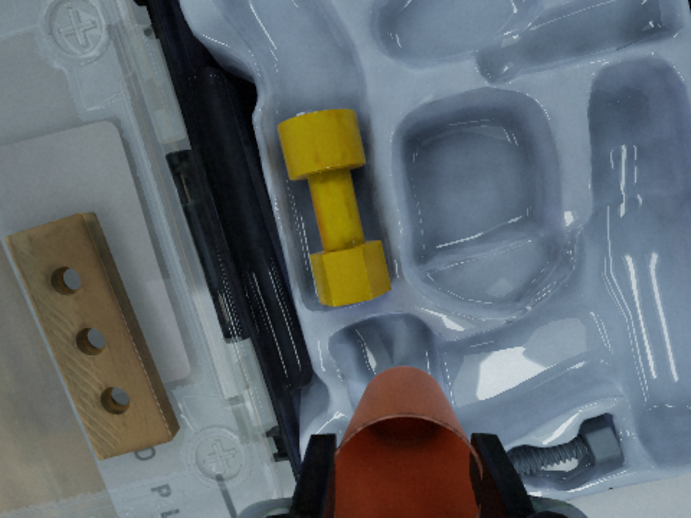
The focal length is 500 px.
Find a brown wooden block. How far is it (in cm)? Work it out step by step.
Pixel: (94, 266)
Edges: (48, 223), (139, 450)
Size in the image = √((139 − 48)² + (450 − 223)²) = 245 px
True size ≈ 11.3 cm
Depth = focal length × true size ÷ size in the image = 500 × 11.3 ÷ 245 = 23.1 cm
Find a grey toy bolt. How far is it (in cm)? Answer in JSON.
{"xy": [601, 438], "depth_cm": 19.7}
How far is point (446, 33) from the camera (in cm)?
18.9
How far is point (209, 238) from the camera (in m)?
0.194
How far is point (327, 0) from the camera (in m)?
0.179
